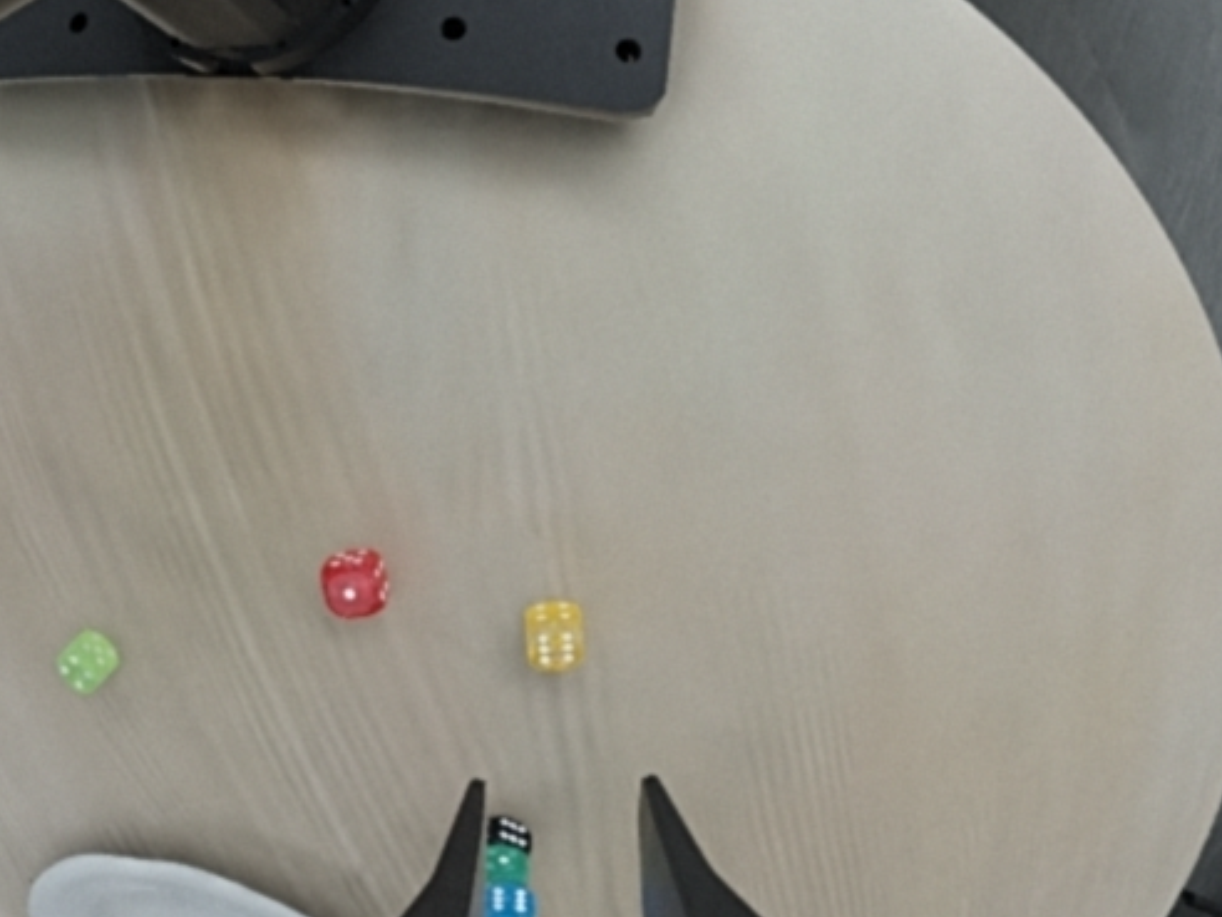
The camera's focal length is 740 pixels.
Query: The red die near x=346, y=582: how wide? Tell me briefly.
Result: About 0.6 inches, judging by the image.
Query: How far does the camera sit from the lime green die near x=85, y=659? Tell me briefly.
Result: Roughly 6.9 inches from the viewpoint.
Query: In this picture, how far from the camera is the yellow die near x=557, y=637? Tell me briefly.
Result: Estimated at 6.8 inches.
